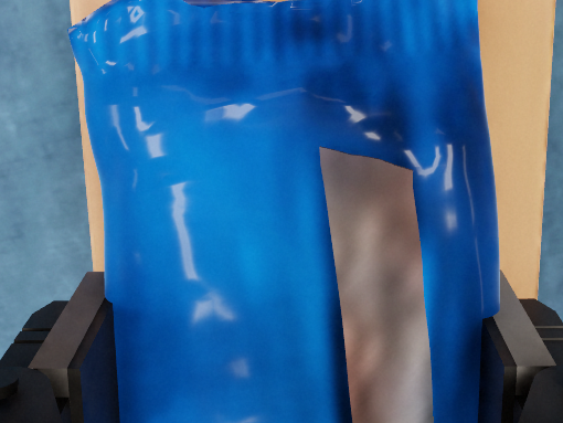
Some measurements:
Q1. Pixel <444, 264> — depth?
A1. 12.7 cm

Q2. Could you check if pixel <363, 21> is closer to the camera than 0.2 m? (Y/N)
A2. Y

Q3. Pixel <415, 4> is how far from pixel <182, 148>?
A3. 3.9 cm

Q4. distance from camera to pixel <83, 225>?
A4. 24.7 cm

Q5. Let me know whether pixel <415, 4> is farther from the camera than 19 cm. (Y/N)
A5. N

